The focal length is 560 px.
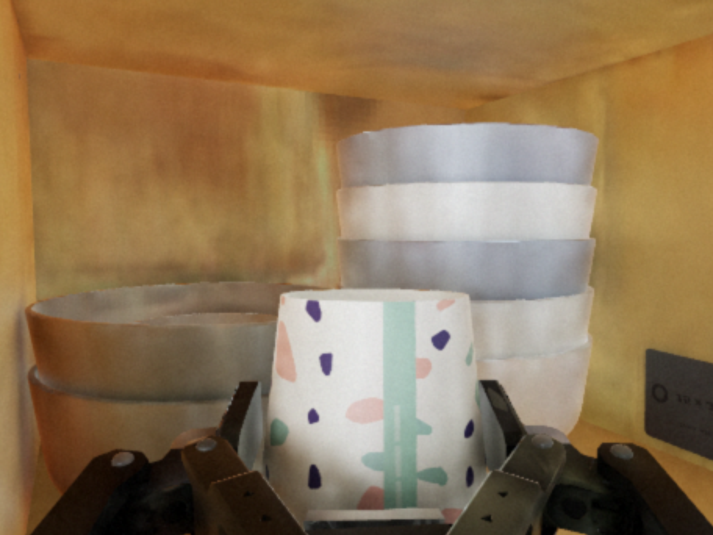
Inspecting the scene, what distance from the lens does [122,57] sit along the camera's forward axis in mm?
365

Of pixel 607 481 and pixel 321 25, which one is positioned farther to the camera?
pixel 321 25

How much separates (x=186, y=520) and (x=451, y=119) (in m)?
0.449

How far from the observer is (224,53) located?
35.8cm

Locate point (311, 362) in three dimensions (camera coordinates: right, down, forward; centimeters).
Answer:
(-1.2, 2.6, 15.6)

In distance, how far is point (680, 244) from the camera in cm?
33.9

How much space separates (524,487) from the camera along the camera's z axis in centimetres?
12.2

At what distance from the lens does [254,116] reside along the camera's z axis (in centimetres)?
44.1

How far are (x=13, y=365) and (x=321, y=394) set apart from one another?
0.159 meters

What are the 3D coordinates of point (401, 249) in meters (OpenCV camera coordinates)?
(0.025, -0.010, 0.319)

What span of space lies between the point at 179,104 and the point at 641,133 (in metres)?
0.322

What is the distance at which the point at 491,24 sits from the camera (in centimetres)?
30.4

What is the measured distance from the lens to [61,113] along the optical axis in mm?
383

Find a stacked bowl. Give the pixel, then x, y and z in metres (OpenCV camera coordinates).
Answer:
[361,210], at (0.003, -0.035, 0.341)

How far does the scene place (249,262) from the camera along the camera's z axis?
0.448m

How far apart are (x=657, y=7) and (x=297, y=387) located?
0.867ft

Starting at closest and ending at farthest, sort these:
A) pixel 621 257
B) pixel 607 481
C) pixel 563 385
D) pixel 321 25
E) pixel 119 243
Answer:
pixel 607 481 → pixel 321 25 → pixel 563 385 → pixel 621 257 → pixel 119 243

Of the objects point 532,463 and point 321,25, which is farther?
point 321,25
